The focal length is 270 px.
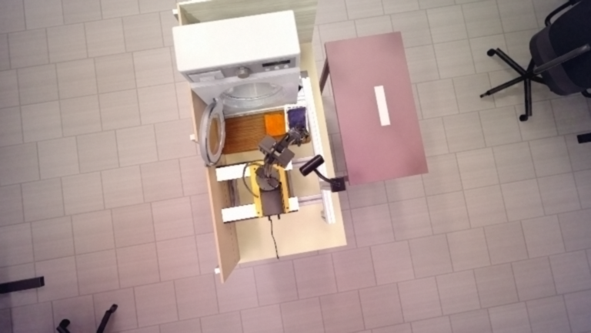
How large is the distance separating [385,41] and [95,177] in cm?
227.1

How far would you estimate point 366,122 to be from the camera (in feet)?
4.593

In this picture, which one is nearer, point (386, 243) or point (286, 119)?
point (286, 119)

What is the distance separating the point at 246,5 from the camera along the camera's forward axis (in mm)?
1070

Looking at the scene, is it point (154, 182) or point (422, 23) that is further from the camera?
point (422, 23)

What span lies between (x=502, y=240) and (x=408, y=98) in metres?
1.559

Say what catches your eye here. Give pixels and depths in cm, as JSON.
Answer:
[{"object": "washing machine door", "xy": [213, 124], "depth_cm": 100.9}, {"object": "washing machine soap drawer", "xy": [201, 79], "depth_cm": 84.0}]

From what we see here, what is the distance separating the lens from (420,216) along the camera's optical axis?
6.912 ft

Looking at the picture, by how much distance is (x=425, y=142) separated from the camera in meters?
2.152

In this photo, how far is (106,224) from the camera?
80.97 inches

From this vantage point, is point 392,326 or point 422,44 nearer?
point 392,326

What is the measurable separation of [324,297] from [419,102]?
1.718m

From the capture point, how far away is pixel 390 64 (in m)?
1.426

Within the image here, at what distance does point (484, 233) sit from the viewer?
82.94 inches

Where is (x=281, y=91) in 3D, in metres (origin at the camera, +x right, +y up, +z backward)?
(-0.059, 0.311, -1.108)

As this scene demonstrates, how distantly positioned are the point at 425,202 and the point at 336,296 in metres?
1.007

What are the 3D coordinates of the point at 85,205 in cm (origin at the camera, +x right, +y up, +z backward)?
(-162.4, -30.0, -206.4)

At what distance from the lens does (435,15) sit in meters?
2.234
